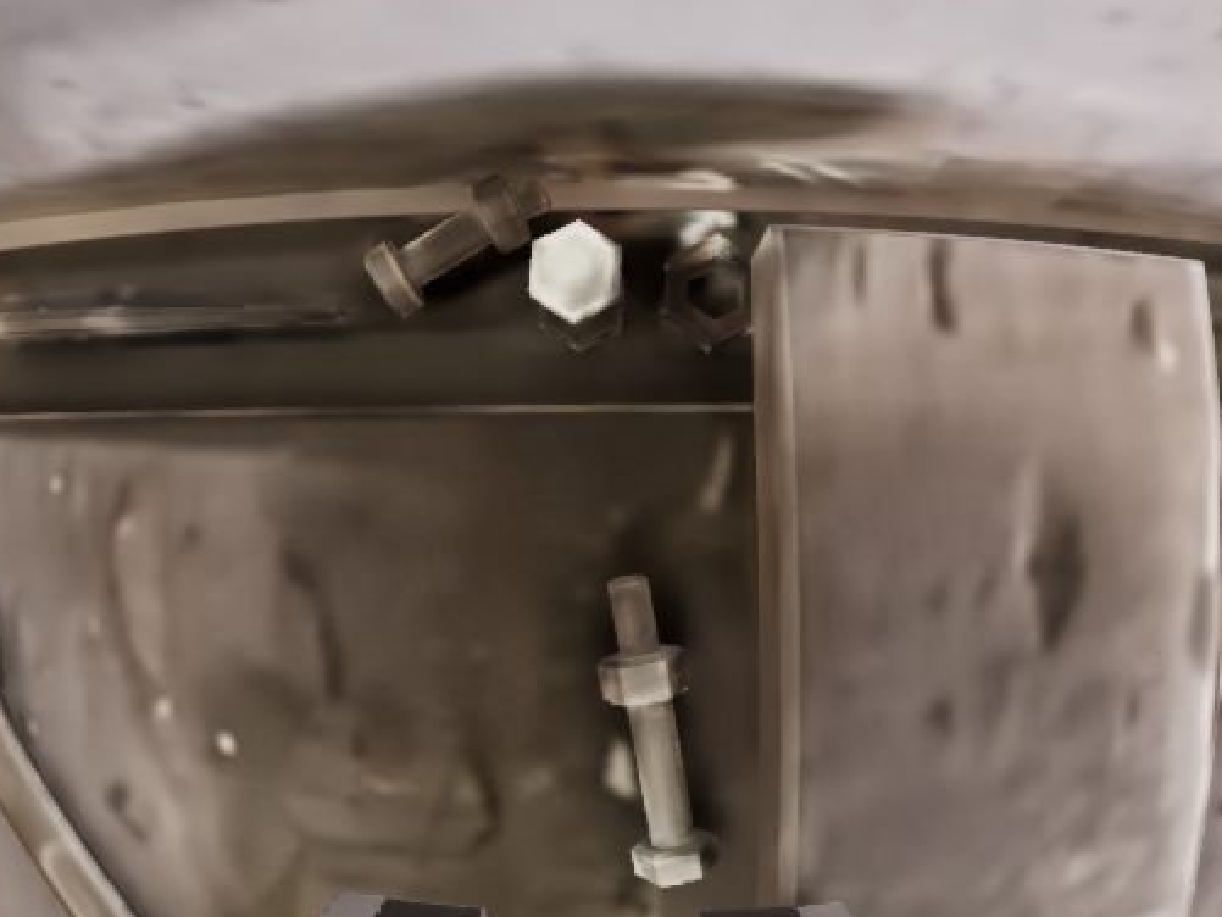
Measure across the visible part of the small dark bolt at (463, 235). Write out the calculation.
Real span ≈ 3.2 cm
Endpoints: (378, 288), (543, 187)
Apparent span = sqrt((543 - 378)^2 + (288 - 187)^2) = 193 px
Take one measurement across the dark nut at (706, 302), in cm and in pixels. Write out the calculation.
Real span ≈ 1.9 cm
Endpoints: (704, 241), (708, 353)
Apparent span = sqrt((708 - 704)^2 + (353 - 241)^2) = 112 px
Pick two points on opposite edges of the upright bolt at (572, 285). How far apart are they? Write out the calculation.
Real span ≈ 1.4 cm
Endpoints: (529, 285), (623, 285)
Apparent span = 623 - 529 = 94 px
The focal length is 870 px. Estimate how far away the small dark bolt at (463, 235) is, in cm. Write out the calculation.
Depth = focal length * real span / apparent span = 870 * 3.2 / 193 = 14.4 cm
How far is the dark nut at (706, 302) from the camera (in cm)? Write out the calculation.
Depth = focal length * real span / apparent span = 870 * 1.9 / 112 = 14.8 cm
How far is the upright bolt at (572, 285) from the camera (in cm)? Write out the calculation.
Depth = focal length * real span / apparent span = 870 * 1.4 / 94 = 13.0 cm
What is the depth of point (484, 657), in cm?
12.5
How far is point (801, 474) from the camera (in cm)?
10.3
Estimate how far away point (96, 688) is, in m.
0.126
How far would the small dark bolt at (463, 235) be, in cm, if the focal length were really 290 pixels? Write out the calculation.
Depth = focal length * real span / apparent span = 290 * 3.2 / 193 = 4.8 cm
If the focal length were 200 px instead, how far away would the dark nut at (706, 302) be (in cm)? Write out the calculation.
Depth = focal length * real span / apparent span = 200 * 1.9 / 112 = 3.4 cm
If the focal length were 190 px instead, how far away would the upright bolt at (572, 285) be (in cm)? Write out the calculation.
Depth = focal length * real span / apparent span = 190 * 1.4 / 94 = 2.8 cm
